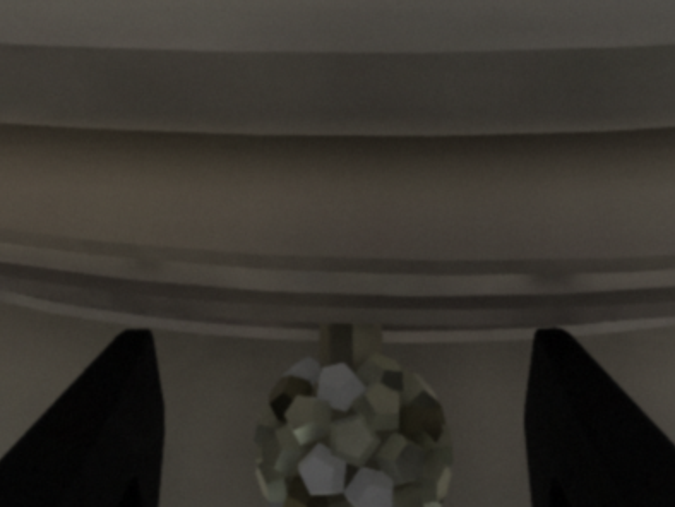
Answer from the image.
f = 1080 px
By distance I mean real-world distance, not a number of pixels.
### Length of the straight line joining the spot at pixel 535,201 and the spot at pixel 112,411? No need to be exact.
4 cm.

### From where the camera sits, does the spot at pixel 424,86 lie nearer than the spot at pixel 112,411? True or false?
True.

### Report the depth value at the spot at pixel 71,244. No need to be exact.
8 cm.

### How far is the spot at pixel 71,244 to the spot at pixel 658,26? No need to be exact.
5 cm.

### Depth of the spot at pixel 535,201 from the viewer? No need to be exact.
8 cm.

### Need depth of the spot at pixel 555,125 from the camera. No need to be exact.
8 cm.

### Can you tell if the spot at pixel 650,43 is more than 10 cm away from the camera? True or false?
False.

